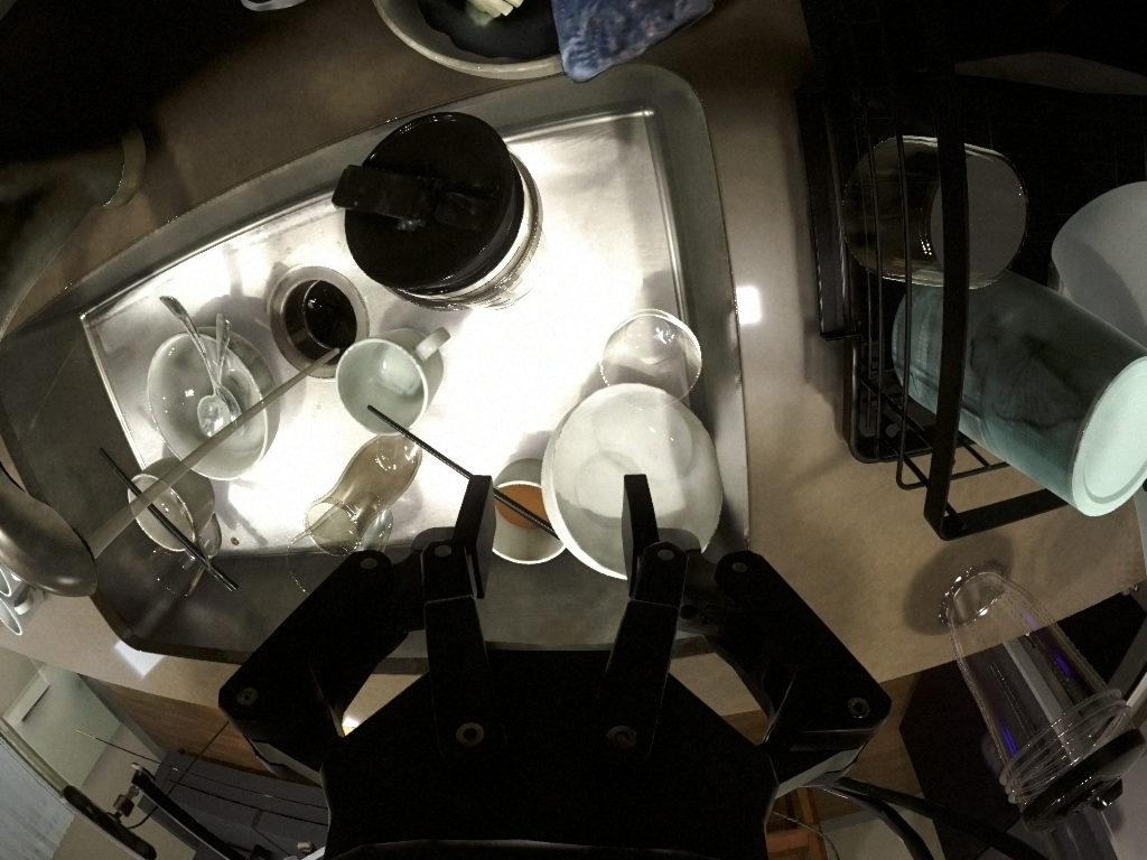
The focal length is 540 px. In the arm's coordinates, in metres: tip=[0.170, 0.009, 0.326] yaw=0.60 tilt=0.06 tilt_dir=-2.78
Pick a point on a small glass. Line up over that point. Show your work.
Small glass: at (662, 354)
Going straight down, the gripper lands at: (588, 301)
Offset right in the image ≈ 0.065 m
Offset up in the image ≈ -0.042 m
Image right, in the arm's axes = (cos(yaw), sin(yaw)) = (cos(0.60), sin(0.60)) = (0.825, 0.565)
Image up, in the arm's axes = (-sin(yaw), cos(yaw)) = (-0.565, 0.825)
Move = offset right × image right + offset up × image up = 0.065 × (0.825, 0.565) + (-0.042) × (-0.565, 0.825) = (0.077, 0.002) m
New position = tip + move = (0.170, 0.009) + (0.077, 0.002) = (0.247, 0.011) m
Distance to move = √(0.077² + 0.002²) = 0.077 m
Lined up before the move (within 0.02 m)? 0.077 ≥ 0.02, so no
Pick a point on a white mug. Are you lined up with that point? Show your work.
White mug: at (397, 375)
Going straight down, the gripper lands at: (588, 301)
Offset right in the image ≈ -0.156 m
Offset up in the image ≈ -0.047 m
Image right, in the arm's axes = (cos(yaw), sin(yaw)) = (cos(0.60), sin(0.60)) = (0.825, 0.565)
Image up, in the arm's axes = (-sin(yaw), cos(yaw)) = (-0.565, 0.825)
Move = offset right × image right + offset up × image up = -0.156 × (0.825, 0.565) + (-0.047) × (-0.565, 0.825) = (-0.102, -0.127) m
New position = tip + move = (0.170, 0.009) + (-0.102, -0.127) = (0.068, -0.118) m
Distance to move = √((-0.102)² + (-0.127)²) = 0.163 m
Lined up (within 0.02 m)? 0.163 ≥ 0.02, so no
